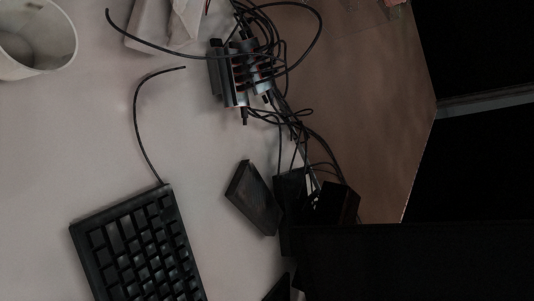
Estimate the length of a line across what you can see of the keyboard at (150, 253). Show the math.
True span ≈ 14.1 cm
Edges: (85, 274), (188, 241)
Span in pixels = sqrt((188 - 85)^2 + (274 - 241)^2) = 108 px
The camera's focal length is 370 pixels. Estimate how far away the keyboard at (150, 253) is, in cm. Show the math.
Depth = focal length * true span / span in pixels = 370 * 14.1 / 108 = 48.3 cm
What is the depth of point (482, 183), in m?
1.305
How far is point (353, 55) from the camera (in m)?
1.087
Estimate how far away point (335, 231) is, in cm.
47.7
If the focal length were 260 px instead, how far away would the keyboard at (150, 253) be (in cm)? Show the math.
Depth = focal length * true span / span in pixels = 260 * 14.1 / 108 = 33.9 cm
